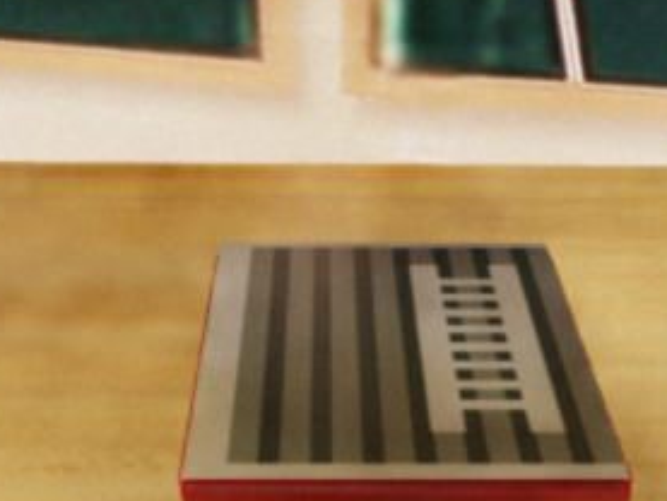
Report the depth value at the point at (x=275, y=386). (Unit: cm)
Depth: 7 cm.
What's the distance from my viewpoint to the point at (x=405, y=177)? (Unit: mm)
Around 187 mm.
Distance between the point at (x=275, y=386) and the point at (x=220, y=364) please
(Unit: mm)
About 4 mm, straight-line.
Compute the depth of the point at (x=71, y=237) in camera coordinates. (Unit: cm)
That's 17 cm.
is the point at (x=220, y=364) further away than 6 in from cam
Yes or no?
No.
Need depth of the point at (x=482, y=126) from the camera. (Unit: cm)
The point at (x=482, y=126) sits about 40 cm away.
